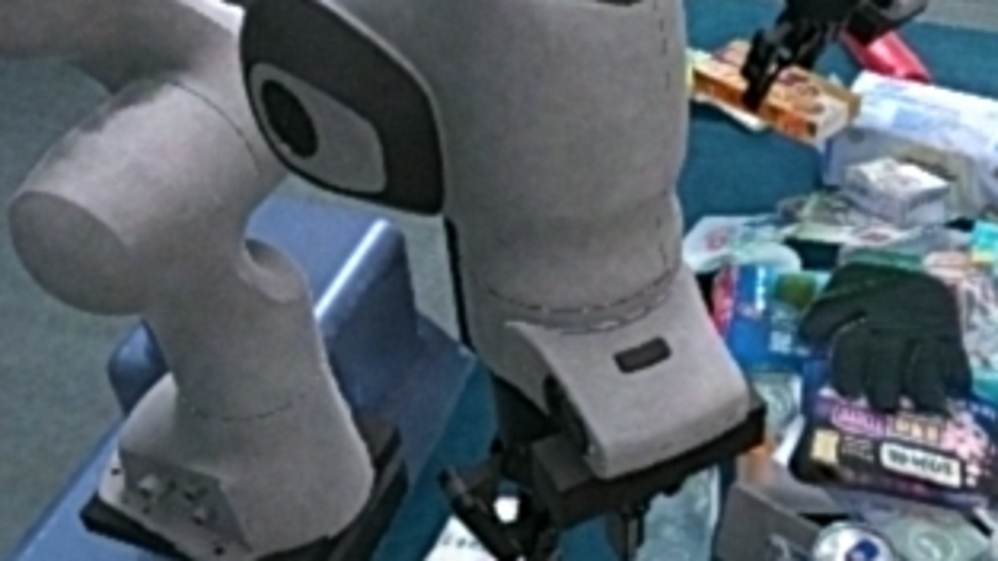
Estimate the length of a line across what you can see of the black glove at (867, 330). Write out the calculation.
True size ≈ 13.2 cm
Edge pixels: (797, 325), (962, 337)
Apparent size = sqrt((962 - 797)^2 + (337 - 325)^2) = 165 px
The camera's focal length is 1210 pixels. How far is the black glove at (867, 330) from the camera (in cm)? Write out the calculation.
Distance from the camera = focal length * true size / apparent size = 1210 * 13.2 / 165 = 96.8 cm
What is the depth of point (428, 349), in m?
1.355
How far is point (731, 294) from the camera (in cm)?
104.0
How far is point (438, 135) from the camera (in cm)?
41.8
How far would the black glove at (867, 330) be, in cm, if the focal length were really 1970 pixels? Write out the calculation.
Distance from the camera = focal length * true size / apparent size = 1970 * 13.2 / 165 = 157.6 cm
